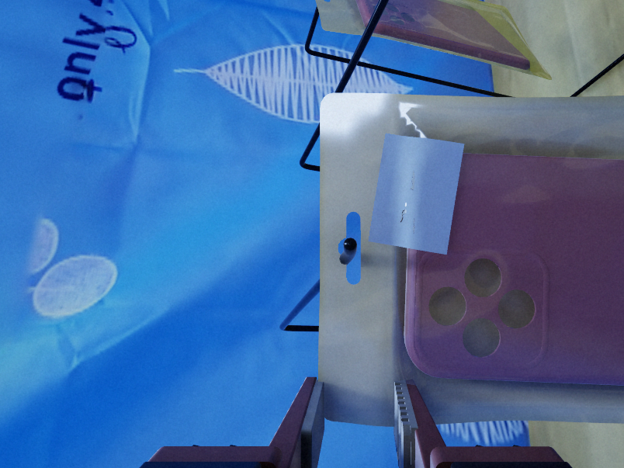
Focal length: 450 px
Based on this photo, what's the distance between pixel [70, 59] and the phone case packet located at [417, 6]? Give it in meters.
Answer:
Roughly 0.369m.
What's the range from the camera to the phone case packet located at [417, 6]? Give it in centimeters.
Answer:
35.9cm, roughly.
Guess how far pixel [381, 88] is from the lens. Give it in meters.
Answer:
Depth: 0.553m.
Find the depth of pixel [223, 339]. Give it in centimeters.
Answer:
That's 41.6cm.
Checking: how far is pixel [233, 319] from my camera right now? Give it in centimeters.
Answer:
That's 42.4cm.
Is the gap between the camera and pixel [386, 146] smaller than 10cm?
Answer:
No
